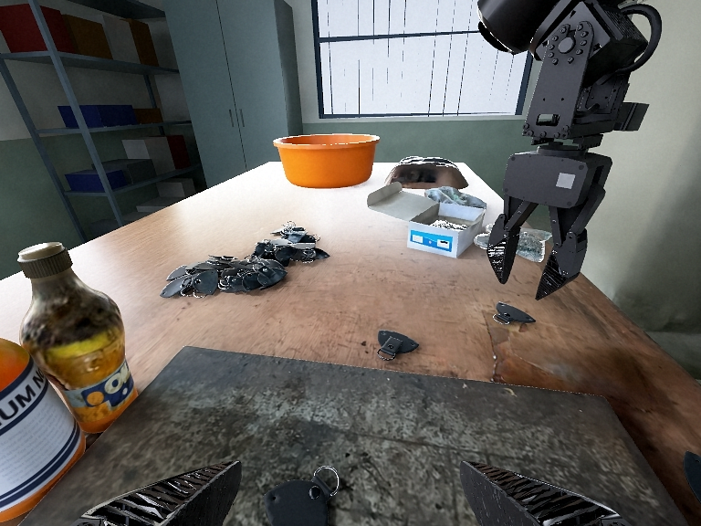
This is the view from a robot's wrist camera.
Query: Distance from the riveted leather fob at pixel (306, 510) to the small bottle at pixel (86, 352)?
Result: Just about 0.206 m.
Query: What is the depth value of the small bottle at pixel (86, 352)?
Result: About 0.236 m.
Query: what is distance of the riveted leather fob at pixel (306, 510) to the camera
Result: I'd say 0.201 m.
